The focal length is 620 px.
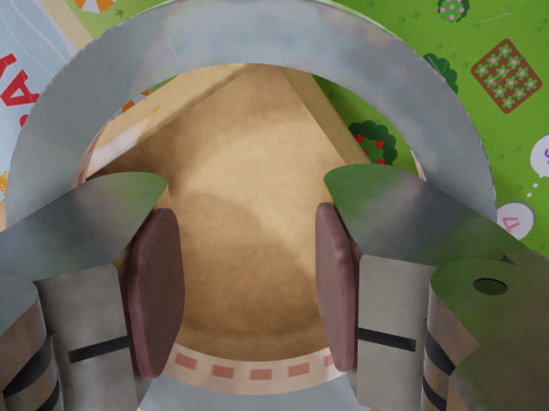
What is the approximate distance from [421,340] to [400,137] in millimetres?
172

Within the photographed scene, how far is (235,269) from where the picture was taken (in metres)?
0.179

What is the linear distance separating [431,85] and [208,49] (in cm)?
4.7

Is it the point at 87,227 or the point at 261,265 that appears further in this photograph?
the point at 261,265

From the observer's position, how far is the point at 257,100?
0.530 ft

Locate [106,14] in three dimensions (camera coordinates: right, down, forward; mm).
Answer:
(-67, -77, 248)

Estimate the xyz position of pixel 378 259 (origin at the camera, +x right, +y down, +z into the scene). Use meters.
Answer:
(0.018, 0.009, 0.105)

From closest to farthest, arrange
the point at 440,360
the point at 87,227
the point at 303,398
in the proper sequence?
the point at 440,360
the point at 87,227
the point at 303,398

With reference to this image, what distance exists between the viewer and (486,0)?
0.247 metres

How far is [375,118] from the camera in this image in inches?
10.45

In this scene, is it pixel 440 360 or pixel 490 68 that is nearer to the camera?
pixel 440 360

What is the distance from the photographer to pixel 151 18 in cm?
12.5

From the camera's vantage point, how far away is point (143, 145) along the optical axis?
6.49 inches

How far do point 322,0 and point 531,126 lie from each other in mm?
173

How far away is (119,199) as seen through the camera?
5.24 inches

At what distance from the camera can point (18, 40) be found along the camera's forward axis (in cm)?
25.1

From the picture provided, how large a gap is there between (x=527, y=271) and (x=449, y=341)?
0.74 inches

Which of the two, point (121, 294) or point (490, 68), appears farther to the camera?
point (490, 68)

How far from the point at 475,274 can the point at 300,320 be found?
0.096 metres

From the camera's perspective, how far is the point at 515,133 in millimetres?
269

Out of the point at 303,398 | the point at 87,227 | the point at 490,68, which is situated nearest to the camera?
the point at 87,227

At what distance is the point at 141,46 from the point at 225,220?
2.38 inches

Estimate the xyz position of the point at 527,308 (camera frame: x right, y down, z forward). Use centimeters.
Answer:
(3.5, 1.4, 8.7)
